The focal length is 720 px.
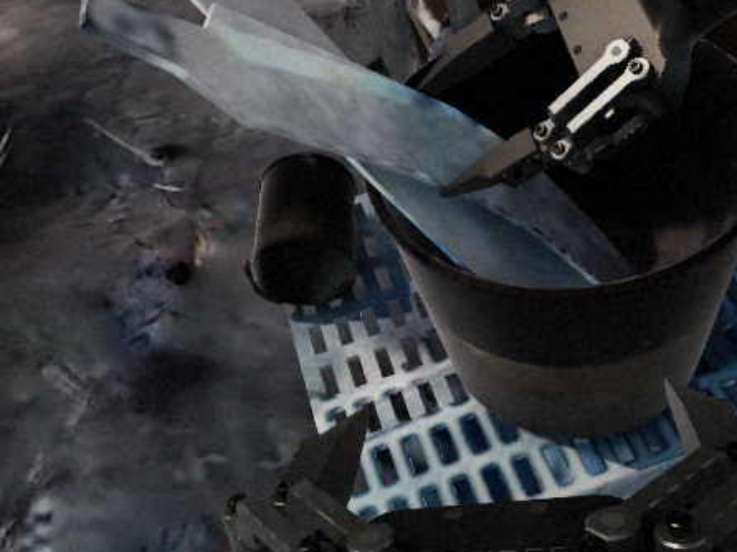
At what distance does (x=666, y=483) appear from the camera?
158 mm

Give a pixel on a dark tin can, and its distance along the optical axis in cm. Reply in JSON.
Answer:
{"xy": [309, 214], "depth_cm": 51.2}

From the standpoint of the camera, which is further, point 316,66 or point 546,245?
point 546,245

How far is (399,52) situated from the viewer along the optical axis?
1.773 ft

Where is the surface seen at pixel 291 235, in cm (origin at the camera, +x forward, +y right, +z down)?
(49.9, -5.3, -2.8)

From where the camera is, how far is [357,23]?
50.4cm

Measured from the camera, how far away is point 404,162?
1.117 feet

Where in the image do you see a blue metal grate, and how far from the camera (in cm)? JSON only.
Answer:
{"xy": [645, 465], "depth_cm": 42.5}

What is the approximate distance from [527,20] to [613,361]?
0.568 feet

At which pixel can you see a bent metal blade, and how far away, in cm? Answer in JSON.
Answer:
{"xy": [258, 55], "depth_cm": 30.4}

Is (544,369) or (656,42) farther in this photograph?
(544,369)

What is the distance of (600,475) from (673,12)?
0.881 feet

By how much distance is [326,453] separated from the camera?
0.223 m

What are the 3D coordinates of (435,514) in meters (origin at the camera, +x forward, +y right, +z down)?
(0.177, 0.016, 0.057)

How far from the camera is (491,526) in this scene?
16.8cm

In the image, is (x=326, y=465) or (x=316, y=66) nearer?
(x=326, y=465)

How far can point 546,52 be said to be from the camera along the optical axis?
42.5cm

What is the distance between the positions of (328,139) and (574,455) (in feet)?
0.835

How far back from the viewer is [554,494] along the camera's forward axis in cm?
42.8

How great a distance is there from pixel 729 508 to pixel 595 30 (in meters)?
0.219
